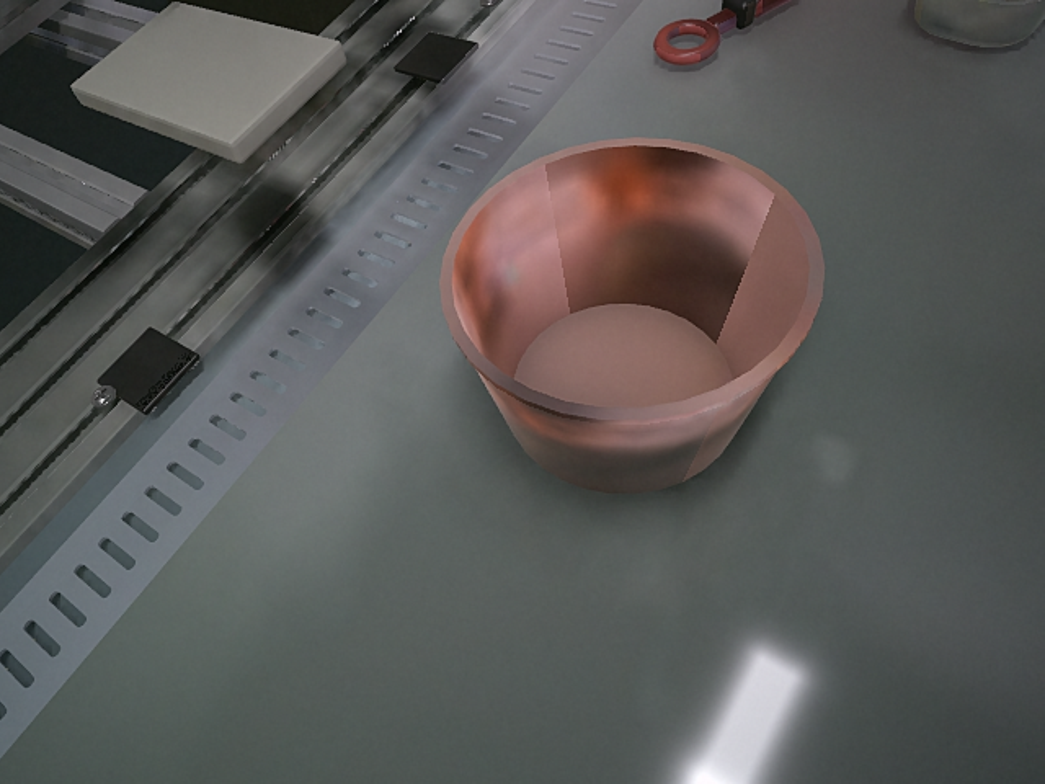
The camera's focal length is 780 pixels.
distance from camera to the copper-coloured bowl?
[A] 49 cm [B] 25 cm
[B]

For a 18 cm opening, is the copper-coloured bowl narrow enough?
[A] No [B] Yes
[B]

